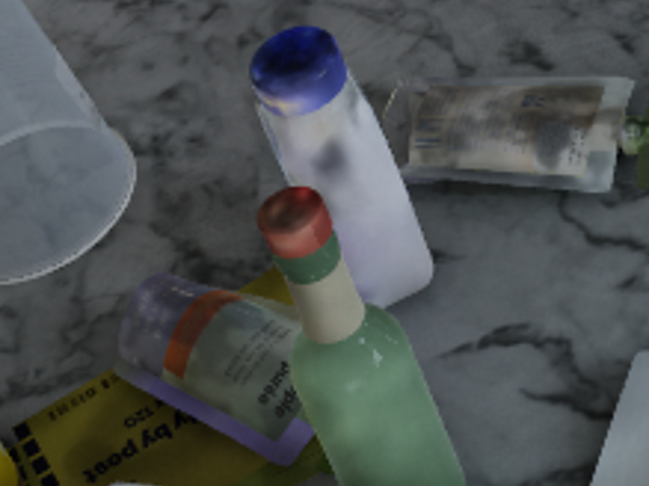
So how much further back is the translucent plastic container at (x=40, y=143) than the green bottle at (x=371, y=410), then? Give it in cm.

Roughly 21.3 centimeters.

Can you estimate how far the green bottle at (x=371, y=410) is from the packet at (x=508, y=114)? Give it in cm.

It's about 23.4 centimeters.

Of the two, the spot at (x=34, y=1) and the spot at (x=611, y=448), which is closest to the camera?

The spot at (x=611, y=448) is closer.

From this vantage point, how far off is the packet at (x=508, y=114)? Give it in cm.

Close to 105.9 centimeters.

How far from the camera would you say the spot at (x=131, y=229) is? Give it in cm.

Roughly 112.4 centimeters.

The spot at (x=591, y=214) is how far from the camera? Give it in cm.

Roughly 103.3 centimeters from the viewpoint.

